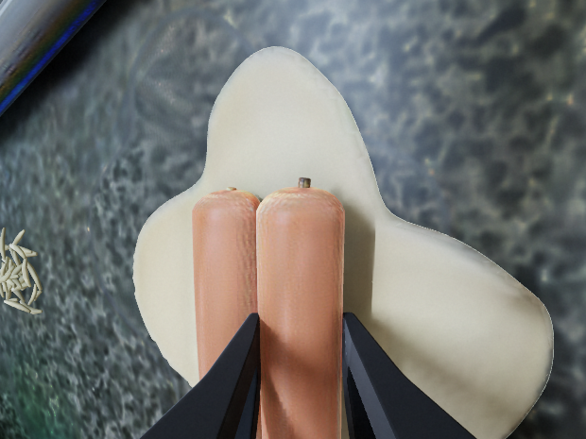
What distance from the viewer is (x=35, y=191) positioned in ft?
0.60

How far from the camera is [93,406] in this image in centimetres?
18.9

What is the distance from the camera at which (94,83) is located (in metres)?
0.16

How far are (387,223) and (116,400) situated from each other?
0.540ft

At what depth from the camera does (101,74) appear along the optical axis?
15.3 centimetres

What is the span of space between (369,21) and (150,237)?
115 millimetres

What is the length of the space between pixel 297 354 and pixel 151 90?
0.12 m

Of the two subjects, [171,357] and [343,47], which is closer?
[343,47]

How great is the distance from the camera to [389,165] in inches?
4.28

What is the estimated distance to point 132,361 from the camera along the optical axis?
0.17 metres

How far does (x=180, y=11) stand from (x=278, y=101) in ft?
0.18

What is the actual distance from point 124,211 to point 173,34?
77mm

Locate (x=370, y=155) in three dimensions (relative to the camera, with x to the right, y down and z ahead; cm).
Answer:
(2.4, -2.0, 11.1)

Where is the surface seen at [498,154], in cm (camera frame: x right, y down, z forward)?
(5.6, -1.8, 9.6)

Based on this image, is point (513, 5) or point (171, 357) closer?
point (513, 5)

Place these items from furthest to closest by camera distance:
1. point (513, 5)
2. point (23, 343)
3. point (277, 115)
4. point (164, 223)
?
1. point (23, 343)
2. point (164, 223)
3. point (277, 115)
4. point (513, 5)

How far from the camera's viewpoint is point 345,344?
0.326 feet

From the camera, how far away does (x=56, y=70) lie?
0.17 meters

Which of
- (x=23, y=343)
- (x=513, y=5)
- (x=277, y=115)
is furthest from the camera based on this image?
(x=23, y=343)

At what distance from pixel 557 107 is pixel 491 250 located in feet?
0.13

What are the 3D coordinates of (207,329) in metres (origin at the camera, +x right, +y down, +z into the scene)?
(-0.028, 0.036, 0.118)

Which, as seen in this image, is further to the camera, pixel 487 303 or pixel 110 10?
pixel 110 10

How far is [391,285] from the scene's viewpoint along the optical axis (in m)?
0.11
